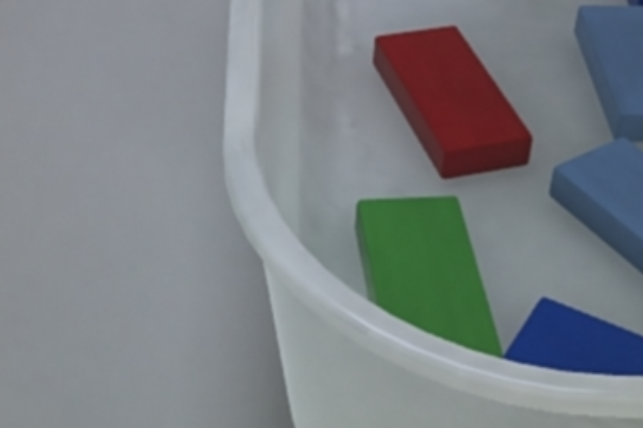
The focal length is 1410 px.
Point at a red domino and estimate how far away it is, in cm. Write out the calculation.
Pixel: (448, 73)
Edge pixels: (410, 125), (490, 77)
Apparent size = sqrt((490 - 410)^2 + (125 - 77)^2) = 93 px
Real size ≈ 2.1 cm
Distance = focal length * real size / apparent size = 1410 * 2.1 / 93 = 31.8 cm
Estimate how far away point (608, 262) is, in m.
0.269
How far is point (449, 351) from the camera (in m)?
0.164
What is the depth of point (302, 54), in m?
0.297
